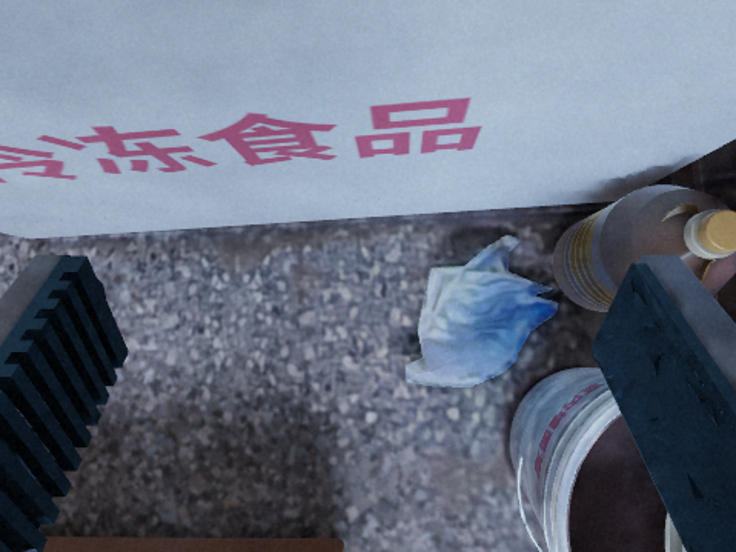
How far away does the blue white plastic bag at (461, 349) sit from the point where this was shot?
About 84.5 centimeters.

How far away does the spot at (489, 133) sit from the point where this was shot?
About 48.4 centimeters.

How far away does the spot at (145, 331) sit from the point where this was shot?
About 91.5 centimeters.

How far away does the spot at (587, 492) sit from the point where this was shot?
About 68.2 centimeters.

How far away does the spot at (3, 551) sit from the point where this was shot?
About 6.2 centimeters.

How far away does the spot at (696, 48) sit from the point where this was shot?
About 34.5 centimeters.

